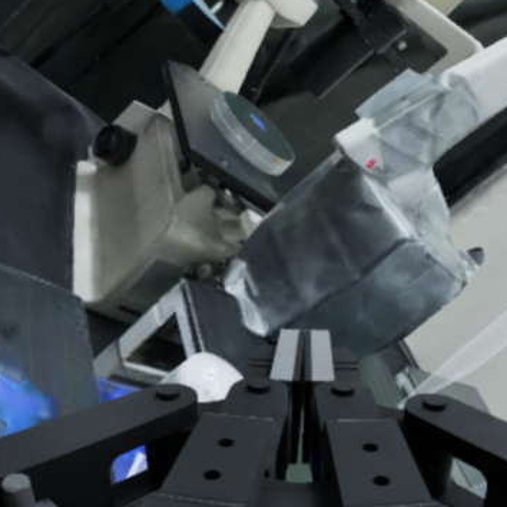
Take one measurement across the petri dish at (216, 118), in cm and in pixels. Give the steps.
Actual size ≈ 8.3 cm
Edges: (209, 108), (272, 174)
Apparent size = √((272 - 209)² + (174 - 108)²) = 91 px
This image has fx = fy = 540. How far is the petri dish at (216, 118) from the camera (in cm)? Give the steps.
Distance from the camera = focal length · actual size / apparent size = 540 · 8.3 / 91 = 49.3 cm
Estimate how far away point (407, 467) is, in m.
0.074
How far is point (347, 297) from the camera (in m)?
0.335
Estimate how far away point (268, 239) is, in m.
0.374
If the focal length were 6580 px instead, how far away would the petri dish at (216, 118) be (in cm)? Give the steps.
Distance from the camera = focal length · actual size / apparent size = 6580 · 8.3 / 91 = 600.2 cm
